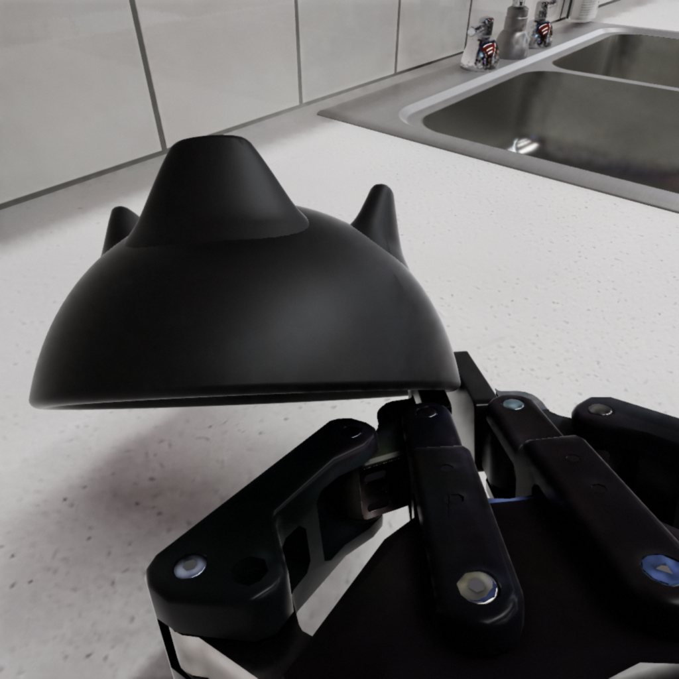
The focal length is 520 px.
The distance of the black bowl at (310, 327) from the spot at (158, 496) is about 154mm.
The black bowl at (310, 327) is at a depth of 108mm.
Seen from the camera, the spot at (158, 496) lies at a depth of 224mm.
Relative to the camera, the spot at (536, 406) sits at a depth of 123mm.
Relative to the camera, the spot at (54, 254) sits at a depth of 378mm.
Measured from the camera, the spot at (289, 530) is 99mm away.
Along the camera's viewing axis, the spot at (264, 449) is 243mm out.
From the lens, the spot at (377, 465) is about 118mm away.
